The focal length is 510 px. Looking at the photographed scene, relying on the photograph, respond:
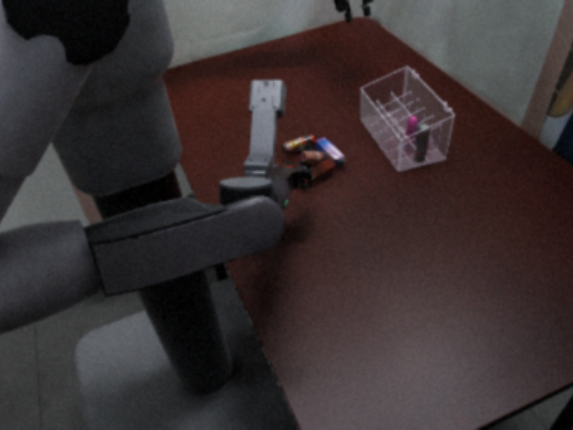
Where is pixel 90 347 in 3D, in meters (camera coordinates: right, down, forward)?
(-0.486, 0.327, 1.257)

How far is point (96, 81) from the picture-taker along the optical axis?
531mm

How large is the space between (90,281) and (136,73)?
0.227m

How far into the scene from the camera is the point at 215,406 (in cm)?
112.4

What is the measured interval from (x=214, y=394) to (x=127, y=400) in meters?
0.198

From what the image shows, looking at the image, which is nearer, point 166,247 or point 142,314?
point 166,247

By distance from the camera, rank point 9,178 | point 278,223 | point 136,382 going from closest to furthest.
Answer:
point 9,178
point 278,223
point 136,382

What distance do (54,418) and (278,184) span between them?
1.158 metres

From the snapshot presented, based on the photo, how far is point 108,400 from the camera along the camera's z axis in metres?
1.152

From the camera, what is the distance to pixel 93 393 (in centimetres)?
116.8

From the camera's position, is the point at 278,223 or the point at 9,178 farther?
the point at 278,223

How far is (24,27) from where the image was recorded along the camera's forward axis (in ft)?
1.132

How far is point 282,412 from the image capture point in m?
1.104

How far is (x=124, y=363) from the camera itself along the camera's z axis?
121.7 cm

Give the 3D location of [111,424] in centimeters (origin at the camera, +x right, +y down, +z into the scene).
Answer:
(-38.4, 45.9, 111.2)

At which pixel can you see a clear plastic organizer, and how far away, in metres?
[417, 99], 0.946 metres

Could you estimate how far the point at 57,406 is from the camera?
1420 millimetres

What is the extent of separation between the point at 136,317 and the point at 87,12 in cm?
106.5
